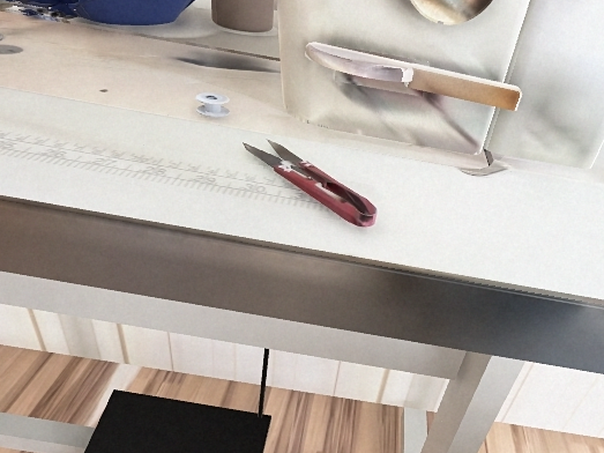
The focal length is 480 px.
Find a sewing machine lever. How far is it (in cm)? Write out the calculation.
Pixel: (434, 84)
Opposite edges: (306, 51), (520, 99)
Size in pixels = sqrt((520 - 306)^2 + (99 - 51)^2) = 219 px
Actual size ≈ 12.9 cm
Distance = focal length * actual size / size in pixels = 480 * 12.9 / 219 = 28.3 cm
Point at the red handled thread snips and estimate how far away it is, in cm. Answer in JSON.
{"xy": [323, 183], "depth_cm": 24.8}
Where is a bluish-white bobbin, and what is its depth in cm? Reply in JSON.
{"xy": [211, 97], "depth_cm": 31.3}
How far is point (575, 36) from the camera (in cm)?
28.6
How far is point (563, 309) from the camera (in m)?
0.210
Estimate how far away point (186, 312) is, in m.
0.667
